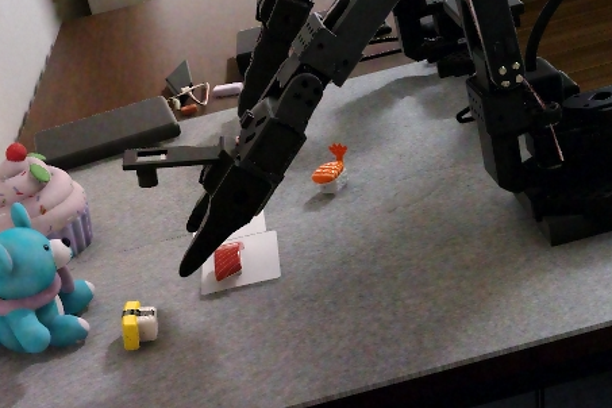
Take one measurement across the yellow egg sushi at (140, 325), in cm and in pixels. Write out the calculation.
True size ≈ 2.7 cm
Endpoints: (121, 325), (158, 325)
Apparent size = 158 - 121 = 37 px
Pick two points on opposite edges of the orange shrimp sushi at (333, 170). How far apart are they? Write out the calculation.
True size ≈ 4.6 cm
Endpoints: (321, 192), (347, 148)
Apparent size = sqrt((347 - 321)^2 + (192 - 148)^2) = 51 px
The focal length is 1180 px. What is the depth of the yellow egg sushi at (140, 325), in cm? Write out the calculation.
Distance from the camera = focal length * true size / apparent size = 1180 * 2.7 / 37 = 86.1 cm
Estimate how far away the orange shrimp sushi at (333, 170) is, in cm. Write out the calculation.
Distance from the camera = focal length * true size / apparent size = 1180 * 4.6 / 51 = 106.4 cm
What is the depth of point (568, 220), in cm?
85.7
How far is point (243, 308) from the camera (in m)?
0.876
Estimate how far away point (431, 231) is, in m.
0.926
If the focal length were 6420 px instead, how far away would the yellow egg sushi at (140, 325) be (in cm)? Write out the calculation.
Distance from the camera = focal length * true size / apparent size = 6420 * 2.7 / 37 = 468.5 cm
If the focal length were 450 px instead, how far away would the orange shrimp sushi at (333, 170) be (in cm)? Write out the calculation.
Distance from the camera = focal length * true size / apparent size = 450 * 4.6 / 51 = 40.6 cm
